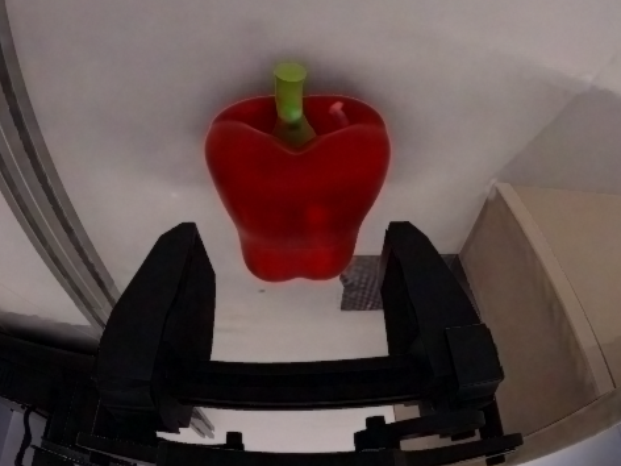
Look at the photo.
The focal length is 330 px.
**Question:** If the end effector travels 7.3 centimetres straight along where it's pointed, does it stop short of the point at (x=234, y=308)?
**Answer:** nope

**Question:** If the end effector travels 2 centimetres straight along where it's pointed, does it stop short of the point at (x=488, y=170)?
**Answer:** yep

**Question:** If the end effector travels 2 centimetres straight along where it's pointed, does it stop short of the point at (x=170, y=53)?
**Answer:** yep

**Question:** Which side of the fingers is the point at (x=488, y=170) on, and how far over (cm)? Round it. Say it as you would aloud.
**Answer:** right eight centimetres

